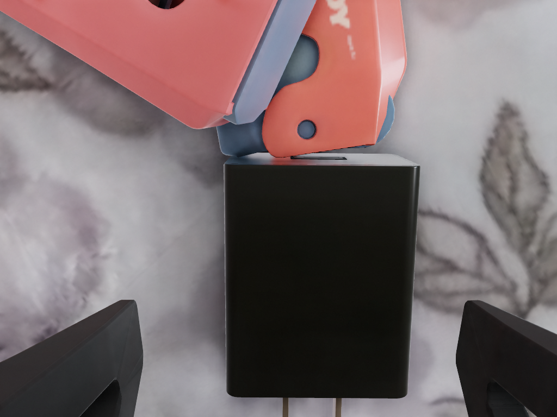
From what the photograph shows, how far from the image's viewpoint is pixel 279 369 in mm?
120

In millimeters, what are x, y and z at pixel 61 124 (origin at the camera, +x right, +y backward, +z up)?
(-55, -140, 21)

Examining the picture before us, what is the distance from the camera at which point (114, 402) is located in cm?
8.9

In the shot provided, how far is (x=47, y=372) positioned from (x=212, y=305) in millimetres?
85

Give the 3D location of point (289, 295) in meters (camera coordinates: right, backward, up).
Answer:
(0.002, -0.117, -0.018)

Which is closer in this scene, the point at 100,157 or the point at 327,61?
the point at 327,61

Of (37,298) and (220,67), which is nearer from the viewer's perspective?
(220,67)

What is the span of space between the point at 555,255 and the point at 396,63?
0.231 feet

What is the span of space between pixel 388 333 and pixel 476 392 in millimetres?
27

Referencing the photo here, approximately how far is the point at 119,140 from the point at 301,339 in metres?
0.068

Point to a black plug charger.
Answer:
(323, 304)

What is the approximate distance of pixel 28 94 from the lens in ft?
0.453

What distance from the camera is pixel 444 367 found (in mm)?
152

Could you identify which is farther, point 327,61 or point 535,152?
point 535,152

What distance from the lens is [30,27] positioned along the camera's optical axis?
11.3cm

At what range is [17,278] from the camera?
0.147 m

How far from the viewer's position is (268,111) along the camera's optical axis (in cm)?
11.6

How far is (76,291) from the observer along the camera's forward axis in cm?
14.8
